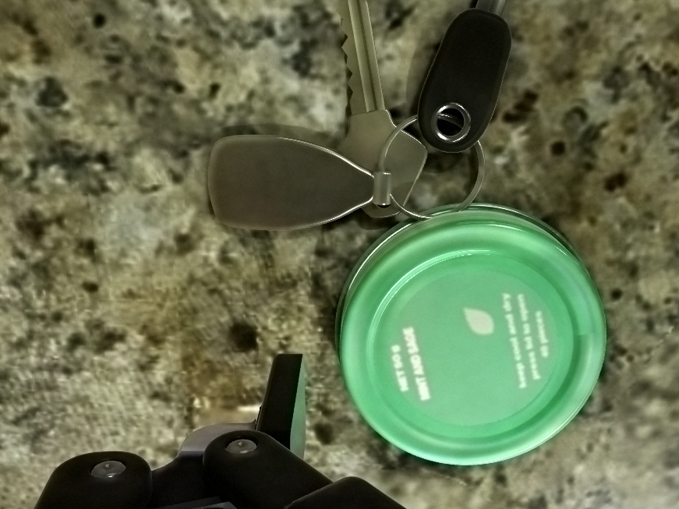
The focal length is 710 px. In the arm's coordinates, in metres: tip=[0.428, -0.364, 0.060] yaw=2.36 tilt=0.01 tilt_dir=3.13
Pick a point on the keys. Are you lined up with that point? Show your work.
Keys: pixel (310, 196)
Spot straight below the gripper: (480, 347)
Error right in the picture ≈ -0.044 m
Error up in the picture ≈ 0.036 m
Picture right, in the arm's axes = (cos(yaw), sin(yaw)) = (cos(2.36), sin(2.36)) = (-0.710, 0.704)
Picture up, in the arm's axes = (-sin(yaw), cos(yaw)) = (-0.704, -0.710)
Move = error right * picture right + error up * picture up = -0.044 * (-0.710, 0.704) + 0.036 * (-0.704, -0.710) = (0.006, -0.057) m
Target = tip + move = (0.428, -0.364) + (0.006, -0.057) = (0.434, -0.421) m
Length of the move = sqrt(0.006^2 + (-0.057)^2) = 0.057 m
Lined up (within 0.02 m)? 0.057 >= 0.02, so no
